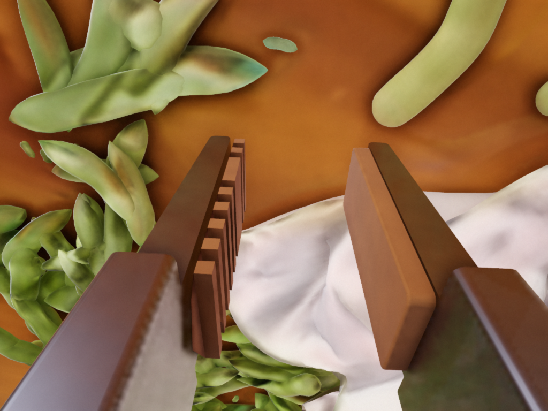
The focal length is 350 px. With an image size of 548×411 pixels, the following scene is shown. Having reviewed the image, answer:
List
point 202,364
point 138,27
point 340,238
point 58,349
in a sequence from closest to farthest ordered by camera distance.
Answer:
point 58,349
point 138,27
point 340,238
point 202,364

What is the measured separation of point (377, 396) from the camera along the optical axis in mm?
129

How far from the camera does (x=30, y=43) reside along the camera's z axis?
0.304ft

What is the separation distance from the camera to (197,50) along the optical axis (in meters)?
0.095

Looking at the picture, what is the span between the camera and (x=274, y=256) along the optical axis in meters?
0.130

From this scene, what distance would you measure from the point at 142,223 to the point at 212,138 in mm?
59

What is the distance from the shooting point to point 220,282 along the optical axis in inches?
1.74

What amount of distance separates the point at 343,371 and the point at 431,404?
0.346 ft

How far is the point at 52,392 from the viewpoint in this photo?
2.3 centimetres

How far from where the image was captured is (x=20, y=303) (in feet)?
0.477

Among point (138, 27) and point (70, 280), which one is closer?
point (138, 27)

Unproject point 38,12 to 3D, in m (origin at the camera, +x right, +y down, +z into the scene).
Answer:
(-0.060, -0.049, 0.088)

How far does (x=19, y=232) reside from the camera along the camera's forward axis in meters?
0.130

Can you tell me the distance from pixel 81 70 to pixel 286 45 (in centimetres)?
5.7

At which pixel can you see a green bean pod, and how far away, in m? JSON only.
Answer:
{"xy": [443, 50], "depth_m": 0.089}

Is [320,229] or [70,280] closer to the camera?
[320,229]

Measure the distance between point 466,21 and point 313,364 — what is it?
0.124m

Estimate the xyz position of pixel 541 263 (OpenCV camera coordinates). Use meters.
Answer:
(0.078, 0.017, 0.101)
